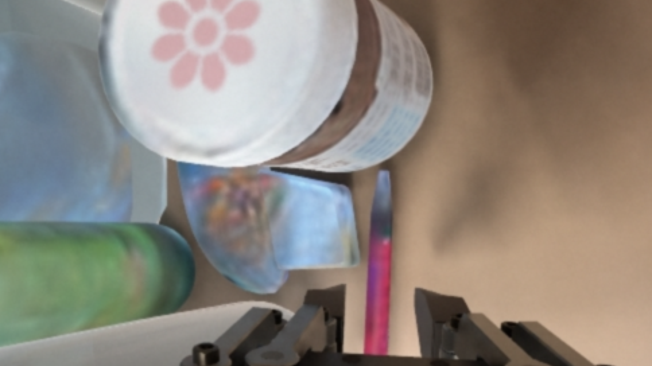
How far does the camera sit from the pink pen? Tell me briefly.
Roughly 25.3 centimeters.
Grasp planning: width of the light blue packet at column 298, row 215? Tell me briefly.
Best guess: 3.8 centimeters.
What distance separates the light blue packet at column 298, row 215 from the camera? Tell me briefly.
It's 26.7 centimeters away.
